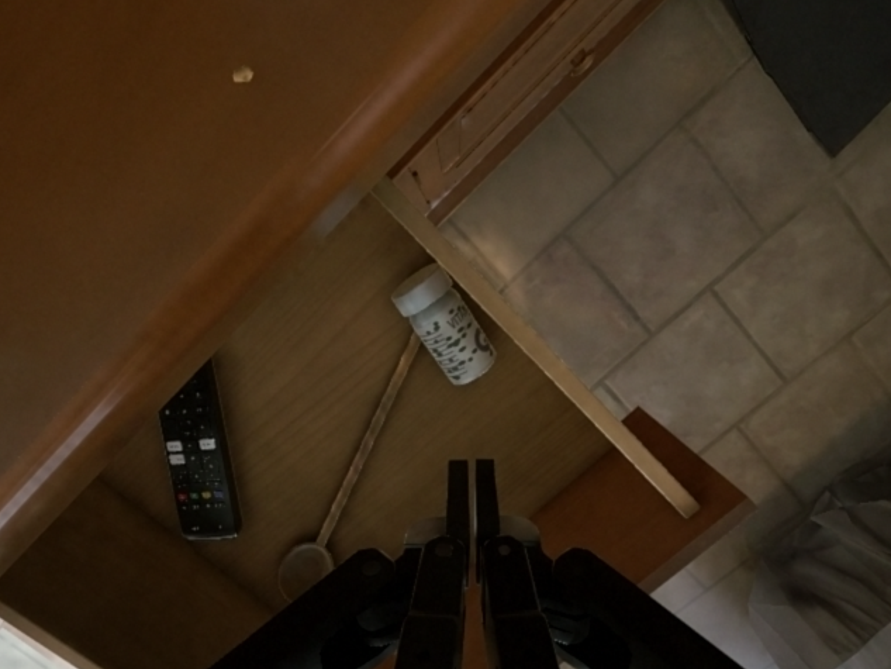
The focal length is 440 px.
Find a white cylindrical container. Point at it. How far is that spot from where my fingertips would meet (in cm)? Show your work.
Where the fingertips would meet: at (470, 481), depth ~ 16.4 cm
White cylindrical container: at (458, 361), depth ~ 30.4 cm
Ahead = object depth - fingertip depth = 30.4 - 16.4 = 14.0 cm
Right of the fingertips ~ -0.5 cm
Down from the fingertips ~ -4.1 cm
Distance = sqrt(ahead**2 + right**2 + down**2) = sqrt(14.0**2 + (-0.5)**2 + (-4.1)**2) = 14.6 cm
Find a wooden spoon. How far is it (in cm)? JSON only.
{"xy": [301, 558], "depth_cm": 37.6}
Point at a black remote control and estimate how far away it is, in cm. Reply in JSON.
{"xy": [192, 410], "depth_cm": 32.7}
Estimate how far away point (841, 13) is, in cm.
84.7
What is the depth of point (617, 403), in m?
1.019
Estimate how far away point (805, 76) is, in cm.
87.0
